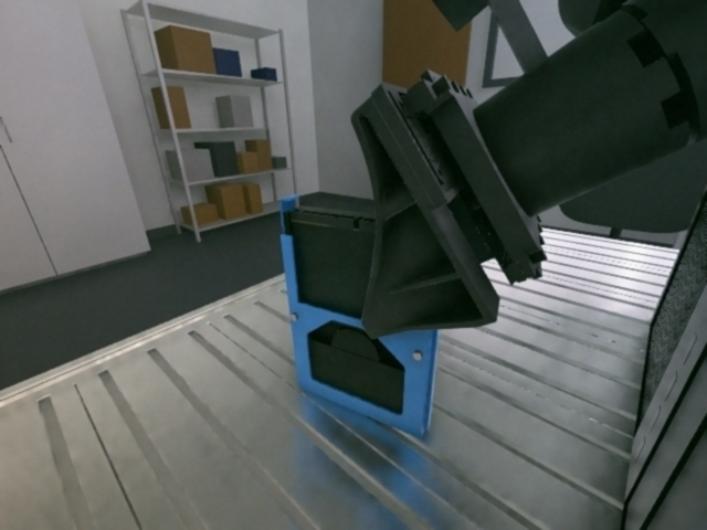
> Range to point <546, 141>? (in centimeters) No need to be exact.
12 cm or so.
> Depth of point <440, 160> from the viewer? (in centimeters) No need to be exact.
Looks like 14 cm.
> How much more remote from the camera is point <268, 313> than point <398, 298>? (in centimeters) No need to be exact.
Point <268, 313> is 21 cm farther back.
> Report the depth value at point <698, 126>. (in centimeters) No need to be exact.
10 cm, roughly.
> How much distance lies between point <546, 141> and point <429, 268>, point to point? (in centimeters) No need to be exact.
My estimate is 7 cm.
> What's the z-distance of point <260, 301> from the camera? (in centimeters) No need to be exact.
40 cm or so.
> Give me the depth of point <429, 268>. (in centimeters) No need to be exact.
Its depth is about 15 cm.
